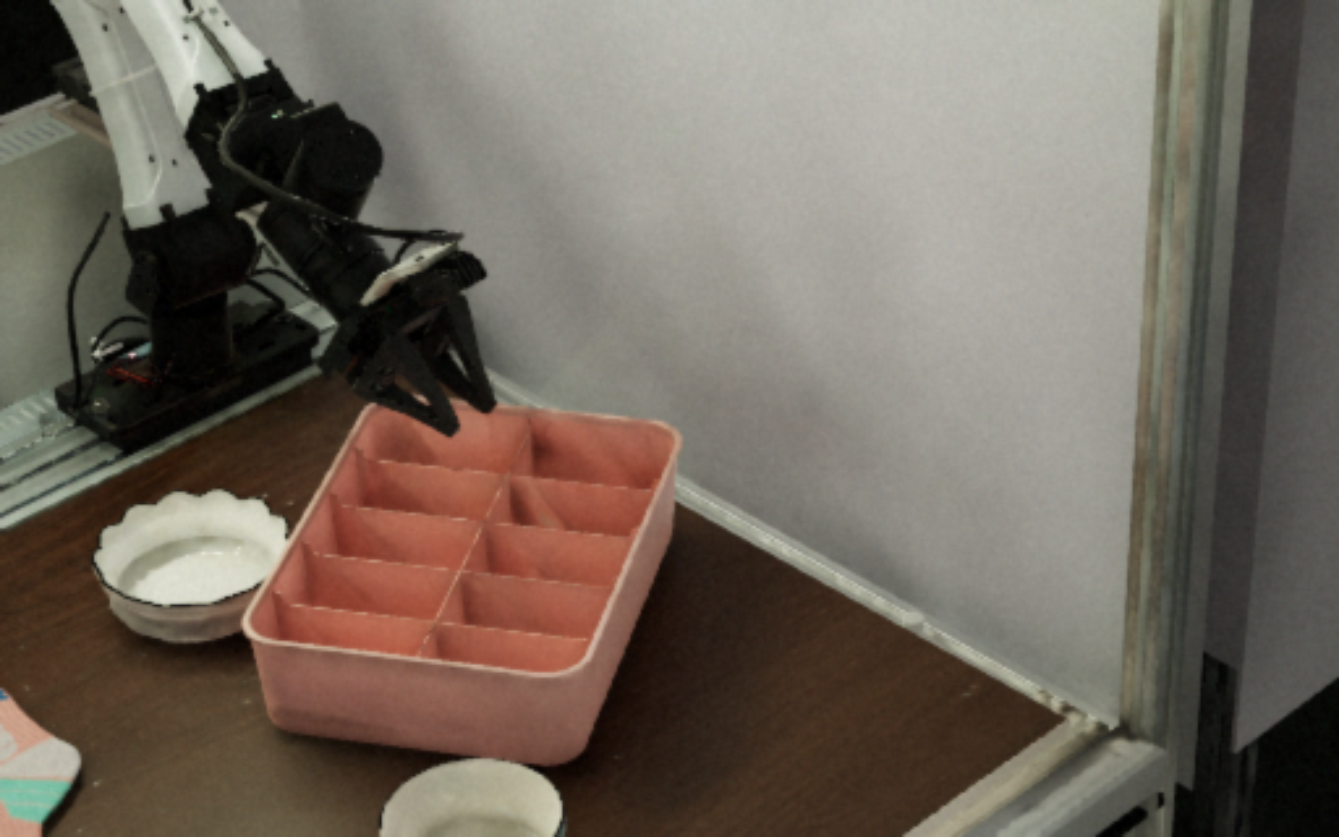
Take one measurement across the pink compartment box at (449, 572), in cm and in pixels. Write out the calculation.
Real span ≈ 24.9 cm
Opposite edges: (282, 551), (645, 598)
Span in pixels = √((645 − 282)² + (598 − 551)²) = 366 px
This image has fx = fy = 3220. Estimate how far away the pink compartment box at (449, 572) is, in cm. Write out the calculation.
Distance = focal length × real span ÷ span in pixels = 3220 × 24.9 ÷ 366 = 219.1 cm
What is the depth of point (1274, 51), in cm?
192.7
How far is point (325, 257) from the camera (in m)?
2.206
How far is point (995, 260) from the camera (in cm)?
211.1
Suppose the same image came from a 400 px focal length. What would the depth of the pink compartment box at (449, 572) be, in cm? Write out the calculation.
Distance = focal length × real span ÷ span in pixels = 400 × 24.9 ÷ 366 = 27.2 cm
